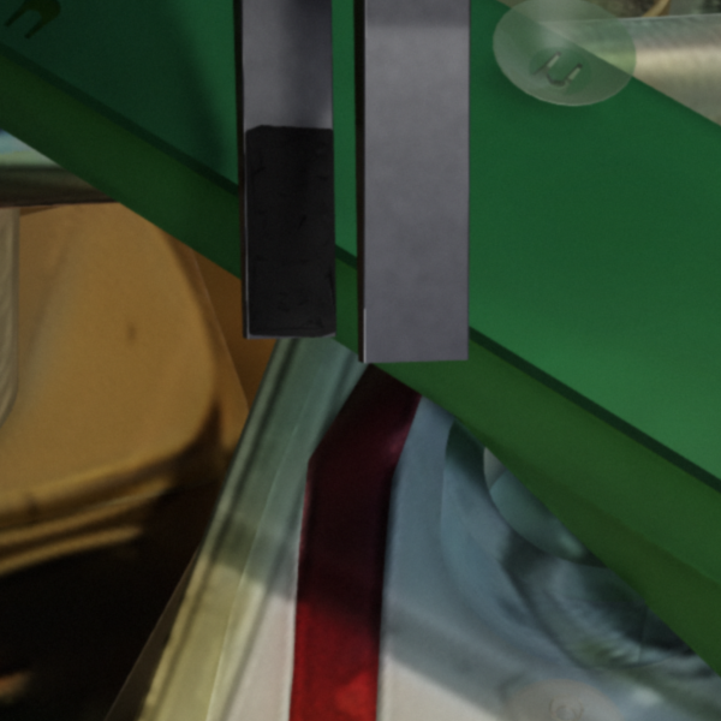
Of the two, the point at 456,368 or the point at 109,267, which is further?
the point at 109,267

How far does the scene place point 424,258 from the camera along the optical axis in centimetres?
53.6

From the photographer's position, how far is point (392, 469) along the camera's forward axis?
83.0 cm

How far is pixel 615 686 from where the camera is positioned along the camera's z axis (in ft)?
2.57

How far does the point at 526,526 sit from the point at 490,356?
0.12 meters

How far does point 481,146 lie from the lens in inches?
29.18

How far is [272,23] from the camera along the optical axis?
63.2 cm

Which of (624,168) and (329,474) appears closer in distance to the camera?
(624,168)

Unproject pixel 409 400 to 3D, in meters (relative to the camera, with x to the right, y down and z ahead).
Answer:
(0.016, 0.013, 0.849)

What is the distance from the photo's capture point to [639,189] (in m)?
0.74

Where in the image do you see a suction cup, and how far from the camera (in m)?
(554, 41), 0.762 m

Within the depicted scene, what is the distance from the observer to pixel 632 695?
0.78 meters

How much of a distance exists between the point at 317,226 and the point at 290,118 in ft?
0.09

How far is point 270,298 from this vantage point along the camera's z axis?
634 mm

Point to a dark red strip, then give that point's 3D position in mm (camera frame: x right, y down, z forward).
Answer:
[327,661], at (-10, 93, 786)

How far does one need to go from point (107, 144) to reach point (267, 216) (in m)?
0.14

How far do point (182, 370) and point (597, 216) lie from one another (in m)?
0.84

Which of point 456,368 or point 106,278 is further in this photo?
point 106,278

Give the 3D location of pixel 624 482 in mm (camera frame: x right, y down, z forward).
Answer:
(74, 34, 715)
